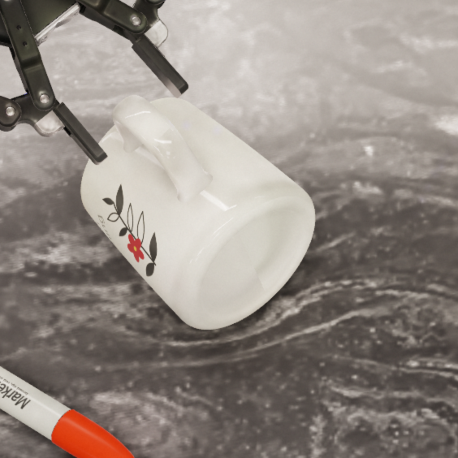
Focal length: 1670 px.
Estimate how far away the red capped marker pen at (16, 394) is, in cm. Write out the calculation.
Real size ~ 2.1 cm
Edge pixels: (5, 412), (25, 381)
Size in the image = sqrt((25 - 5)**2 + (412 - 381)**2) = 37 px
Distance = focal length * real size / size in the image = 1670 * 2.1 / 37 = 94.8 cm
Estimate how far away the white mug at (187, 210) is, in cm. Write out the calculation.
Real size ~ 13.4 cm
Edge pixels: (100, 141), (282, 286)
Size in the image = sqrt((282 - 100)**2 + (286 - 141)**2) = 233 px
Distance = focal length * real size / size in the image = 1670 * 13.4 / 233 = 96.0 cm
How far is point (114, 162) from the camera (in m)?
0.94
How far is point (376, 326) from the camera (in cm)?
96.3
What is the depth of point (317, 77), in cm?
104.3
